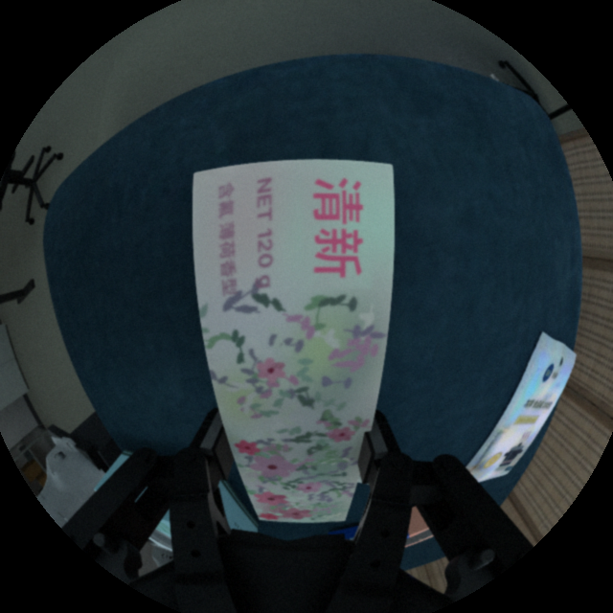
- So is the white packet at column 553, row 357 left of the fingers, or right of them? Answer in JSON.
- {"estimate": "right"}
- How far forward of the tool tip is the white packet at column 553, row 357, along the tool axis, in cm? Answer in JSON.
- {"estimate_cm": 5.1}
